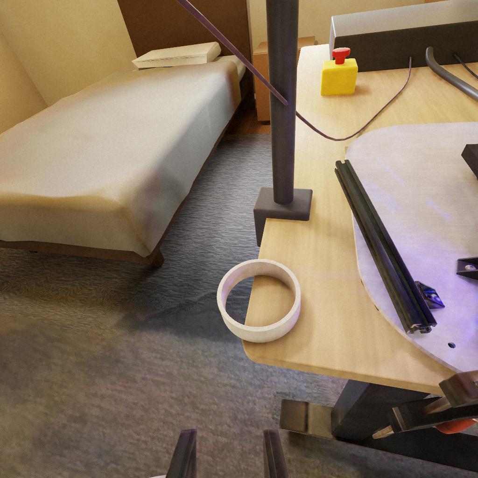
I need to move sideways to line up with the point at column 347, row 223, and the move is 0.149 meters to the right.
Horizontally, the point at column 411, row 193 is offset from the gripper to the right.
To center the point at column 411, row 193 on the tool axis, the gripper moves 0.245 meters to the right and 0.198 meters up.
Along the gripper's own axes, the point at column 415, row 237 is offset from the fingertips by 0.214 meters to the right, 0.129 meters up and 0.168 meters forward.
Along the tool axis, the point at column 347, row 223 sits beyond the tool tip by 0.204 meters.
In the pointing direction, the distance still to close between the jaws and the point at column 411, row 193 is 0.213 meters.
